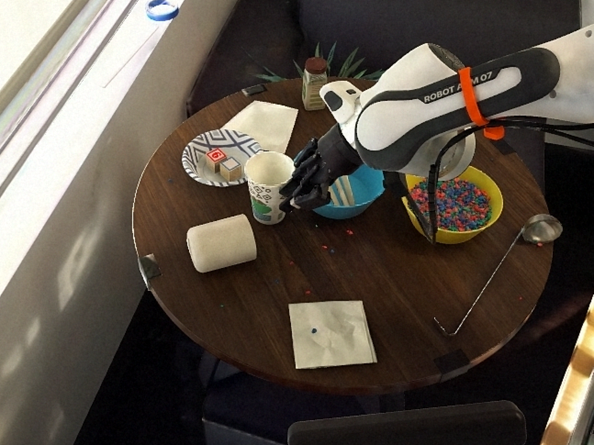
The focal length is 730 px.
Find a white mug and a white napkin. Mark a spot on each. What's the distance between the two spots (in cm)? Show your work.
White mug: pixel (232, 239), depth ≈ 120.4 cm
White napkin: pixel (346, 322), depth ≈ 116.8 cm
Offset across the image ≈ 22.7 cm
Depth offset = 120.4 - 116.8 = 3.6 cm
Total distance = sqrt(offset across the image^2 + depth offset^2) = sqrt(22.7^2 + 3.6^2) = 23.0 cm
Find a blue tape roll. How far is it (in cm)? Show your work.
Position in the image: (161, 0)
Edge pixels: (145, 8), (178, 8)
Size in pixels = 178 - 145 = 33 px
True size ≈ 9.7 cm
Depth = focal length * true size / size in pixels = 730 * 9.7 / 33 = 214.6 cm
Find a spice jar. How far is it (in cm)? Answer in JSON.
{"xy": [316, 85], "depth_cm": 148.4}
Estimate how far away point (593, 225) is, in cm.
266.2
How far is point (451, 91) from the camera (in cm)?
84.0
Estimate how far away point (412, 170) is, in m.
0.929
